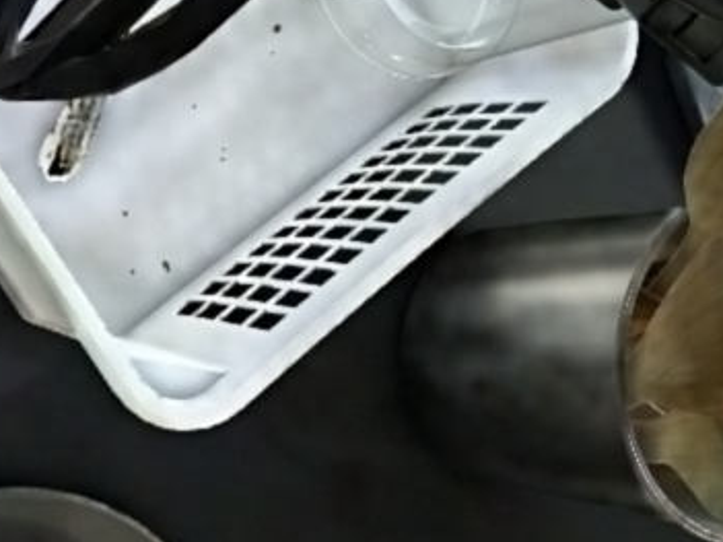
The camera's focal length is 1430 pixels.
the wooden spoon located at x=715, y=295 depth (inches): 18.1
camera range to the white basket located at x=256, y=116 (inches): 25.2
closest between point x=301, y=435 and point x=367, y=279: point x=367, y=279
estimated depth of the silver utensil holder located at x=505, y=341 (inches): 24.0
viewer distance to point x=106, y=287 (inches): 23.6
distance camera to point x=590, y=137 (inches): 29.4
